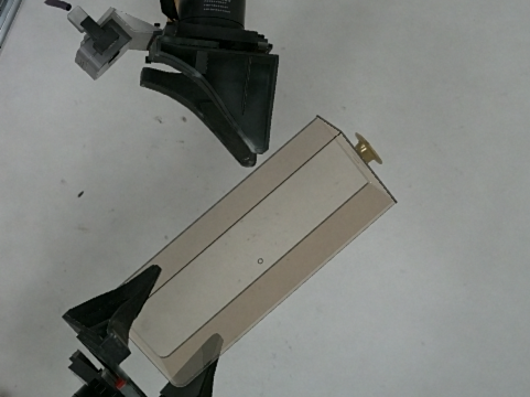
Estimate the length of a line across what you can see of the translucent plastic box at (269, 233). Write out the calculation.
Physical size: about 23.6 cm
Endpoints: (138, 347), (371, 146)
Size in pixels = sqrt((371 - 138)^2 + (347 - 146)^2) = 308 px
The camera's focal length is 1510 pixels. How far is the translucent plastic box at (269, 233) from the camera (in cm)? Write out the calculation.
Depth = focal length * physical size / size in pixels = 1510 * 23.6 / 308 = 115.7 cm
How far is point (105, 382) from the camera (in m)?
1.06
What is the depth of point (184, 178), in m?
1.61
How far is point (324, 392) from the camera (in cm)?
158.3
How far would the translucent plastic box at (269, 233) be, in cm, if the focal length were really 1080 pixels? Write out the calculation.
Depth = focal length * physical size / size in pixels = 1080 * 23.6 / 308 = 82.8 cm
